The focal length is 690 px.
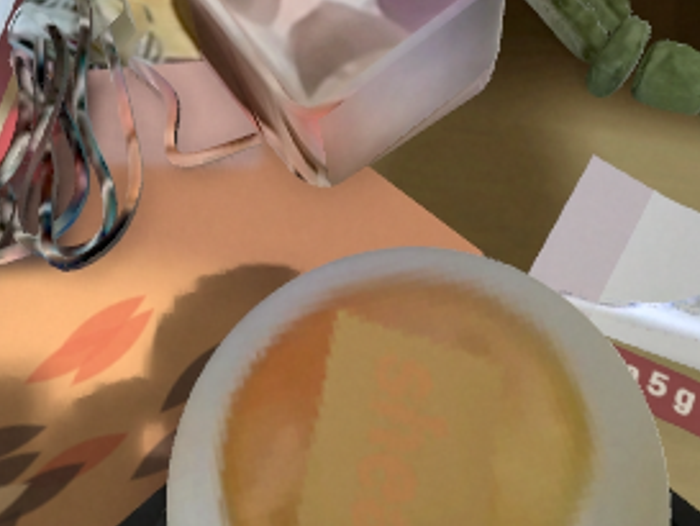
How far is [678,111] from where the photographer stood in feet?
0.852

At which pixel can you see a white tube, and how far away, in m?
[652,247], 0.243 m

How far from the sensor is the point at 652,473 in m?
0.091

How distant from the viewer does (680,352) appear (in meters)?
0.223

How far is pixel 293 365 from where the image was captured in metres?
0.099

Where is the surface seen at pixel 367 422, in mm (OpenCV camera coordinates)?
(3, 22, 96)

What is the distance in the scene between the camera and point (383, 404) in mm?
96

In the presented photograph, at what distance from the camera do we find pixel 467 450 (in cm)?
9.3

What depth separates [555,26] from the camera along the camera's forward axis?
0.903 feet

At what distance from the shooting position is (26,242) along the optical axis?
24.8cm

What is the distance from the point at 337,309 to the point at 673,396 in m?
0.168

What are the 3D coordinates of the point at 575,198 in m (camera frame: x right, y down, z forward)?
(0.086, -0.023, 0.253)

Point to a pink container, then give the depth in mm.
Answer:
(383, 3), 246 mm
